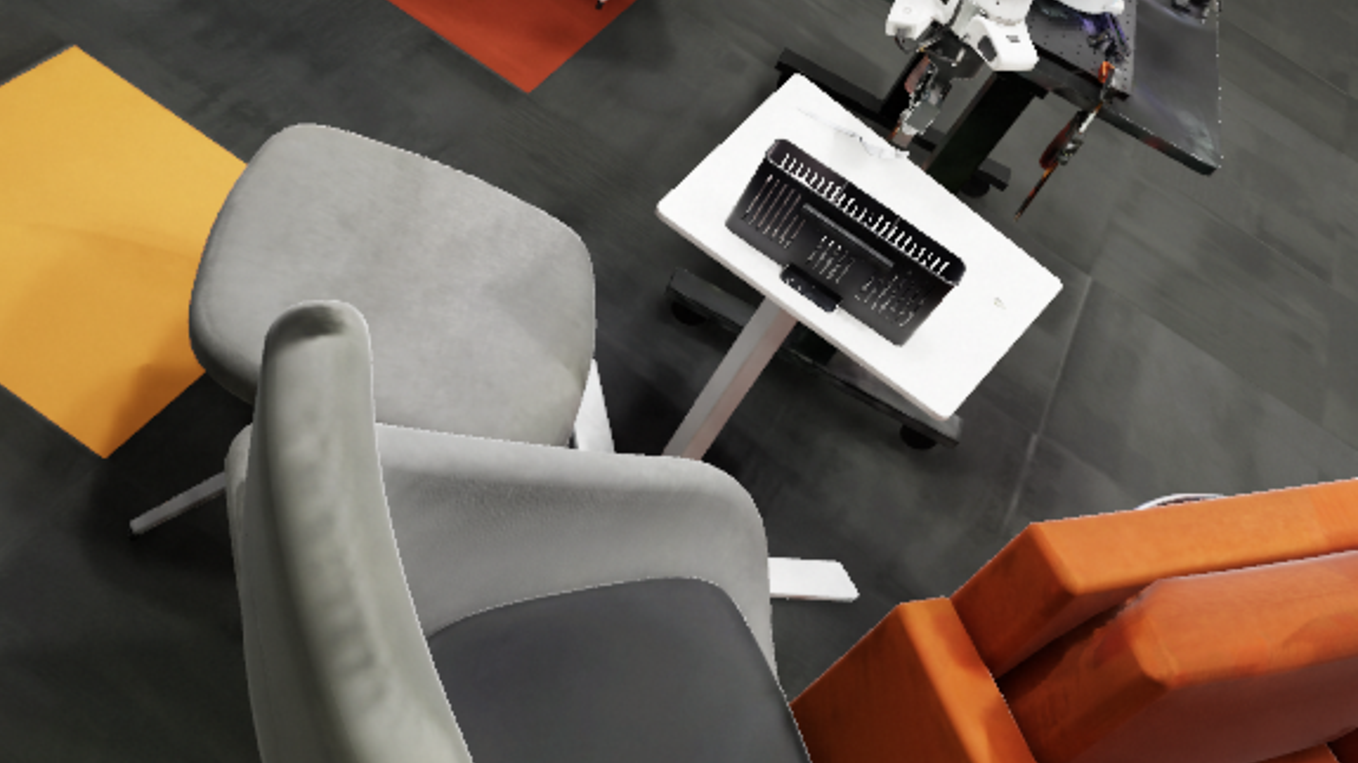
1. What's the biggest dimension of the black rack @ x=905, y=303 in m?
0.25
2. Could you tell me the width of the black rack @ x=905, y=303 in m?
0.11
